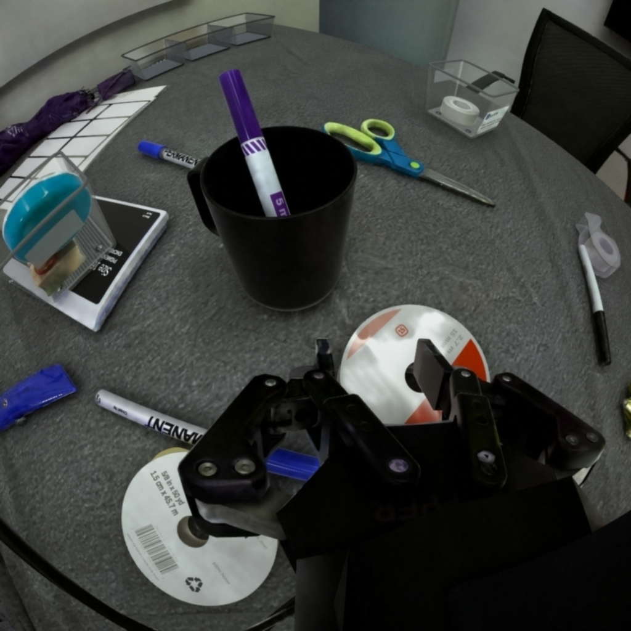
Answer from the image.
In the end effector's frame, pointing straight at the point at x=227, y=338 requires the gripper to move down.
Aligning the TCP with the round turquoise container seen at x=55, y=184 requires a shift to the left.
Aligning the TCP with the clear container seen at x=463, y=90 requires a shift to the right.
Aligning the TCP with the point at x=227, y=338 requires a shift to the left.
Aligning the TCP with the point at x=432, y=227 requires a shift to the right.
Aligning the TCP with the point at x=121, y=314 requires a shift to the left.
